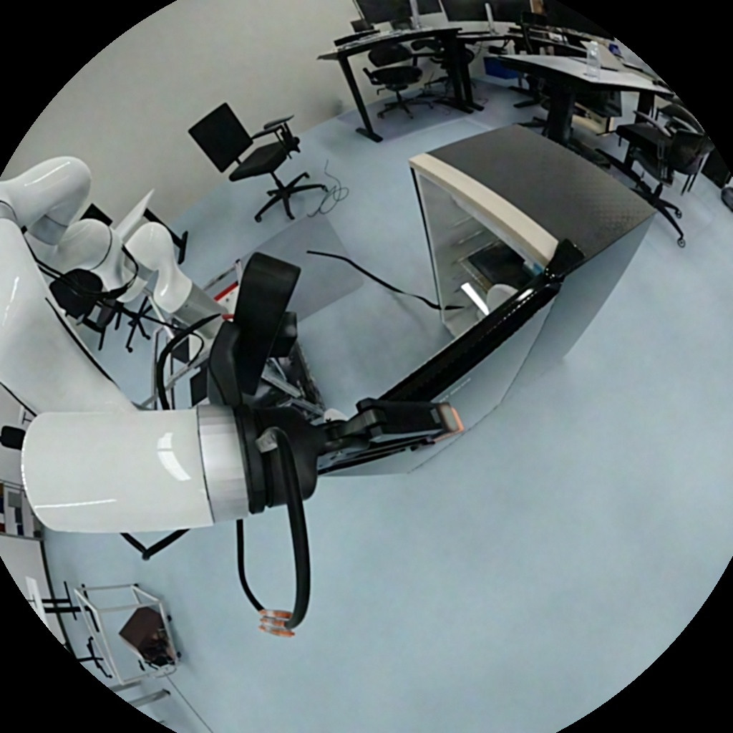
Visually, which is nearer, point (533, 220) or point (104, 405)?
point (104, 405)

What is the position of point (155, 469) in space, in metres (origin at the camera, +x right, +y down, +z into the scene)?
(-0.117, 0.057, 0.120)

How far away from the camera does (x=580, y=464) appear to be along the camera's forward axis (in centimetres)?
87.3

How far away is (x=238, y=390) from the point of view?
0.605 feet

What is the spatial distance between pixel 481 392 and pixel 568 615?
114.5 cm

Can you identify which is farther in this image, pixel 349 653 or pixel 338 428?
pixel 349 653

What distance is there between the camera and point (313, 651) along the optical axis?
86.1cm

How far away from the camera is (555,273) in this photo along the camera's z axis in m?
0.33

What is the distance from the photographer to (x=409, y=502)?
1044mm

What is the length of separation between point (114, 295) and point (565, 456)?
1452mm

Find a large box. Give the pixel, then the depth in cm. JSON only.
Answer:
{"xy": [464, 198], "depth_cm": 46.6}

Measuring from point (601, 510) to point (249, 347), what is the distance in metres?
1.33

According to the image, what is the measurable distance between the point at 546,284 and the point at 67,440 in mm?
528

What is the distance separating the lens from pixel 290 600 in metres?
1.00

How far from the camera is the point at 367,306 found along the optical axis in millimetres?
1441

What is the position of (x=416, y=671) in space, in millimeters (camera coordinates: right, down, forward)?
(219, 1342, 713)

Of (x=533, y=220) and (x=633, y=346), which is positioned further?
(x=633, y=346)

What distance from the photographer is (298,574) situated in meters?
0.09
